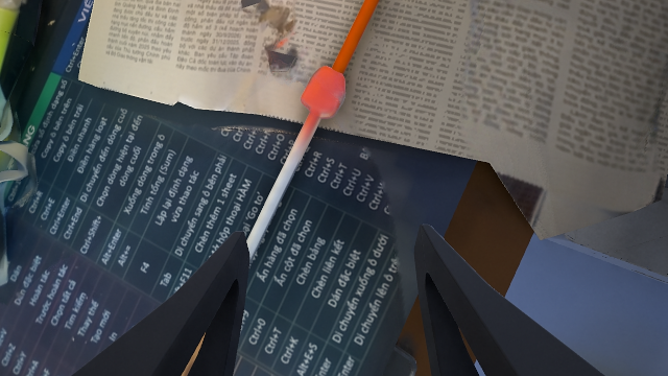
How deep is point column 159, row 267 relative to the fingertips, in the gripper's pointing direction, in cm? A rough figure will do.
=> 7 centimetres
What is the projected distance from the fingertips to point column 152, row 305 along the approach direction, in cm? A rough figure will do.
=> 5 centimetres
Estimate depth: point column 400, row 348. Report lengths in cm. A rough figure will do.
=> 21 centimetres
